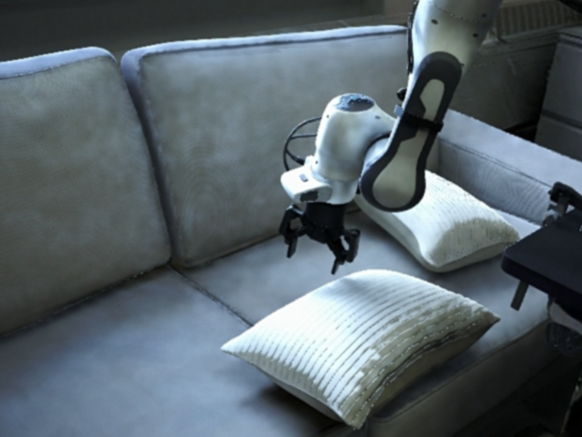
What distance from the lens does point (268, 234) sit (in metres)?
1.656

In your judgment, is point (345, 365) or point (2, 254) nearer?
point (345, 365)

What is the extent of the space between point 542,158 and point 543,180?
15.4 centimetres

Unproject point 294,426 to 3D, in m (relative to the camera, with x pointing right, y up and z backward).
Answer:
(0.005, -0.335, -1.078)

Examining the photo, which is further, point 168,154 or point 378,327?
point 168,154

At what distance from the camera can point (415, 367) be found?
1.128 metres

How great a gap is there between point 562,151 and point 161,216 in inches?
73.81

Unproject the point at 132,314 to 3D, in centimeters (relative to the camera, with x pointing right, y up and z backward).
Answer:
(-32.7, -19.9, -137.6)

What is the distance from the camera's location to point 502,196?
73.59 inches

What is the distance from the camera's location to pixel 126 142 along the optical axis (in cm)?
141.9

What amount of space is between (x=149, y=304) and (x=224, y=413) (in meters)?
0.402

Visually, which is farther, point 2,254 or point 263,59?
point 263,59

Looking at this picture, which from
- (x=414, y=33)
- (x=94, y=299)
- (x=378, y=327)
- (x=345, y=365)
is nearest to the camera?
(x=414, y=33)

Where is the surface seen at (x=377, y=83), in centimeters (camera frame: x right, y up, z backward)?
(23.7, 36.9, -182.9)

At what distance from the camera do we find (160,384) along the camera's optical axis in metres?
1.157

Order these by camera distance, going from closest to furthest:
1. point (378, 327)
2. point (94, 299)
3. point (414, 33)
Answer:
point (414, 33) < point (378, 327) < point (94, 299)

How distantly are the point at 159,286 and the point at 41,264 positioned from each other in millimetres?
275

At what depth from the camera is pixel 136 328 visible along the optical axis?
4.349ft

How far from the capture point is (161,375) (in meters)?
1.179

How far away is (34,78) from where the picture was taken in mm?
1292

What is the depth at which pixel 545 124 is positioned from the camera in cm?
274.8

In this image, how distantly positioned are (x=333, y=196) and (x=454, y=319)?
0.315 meters

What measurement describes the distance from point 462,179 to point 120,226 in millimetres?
1039
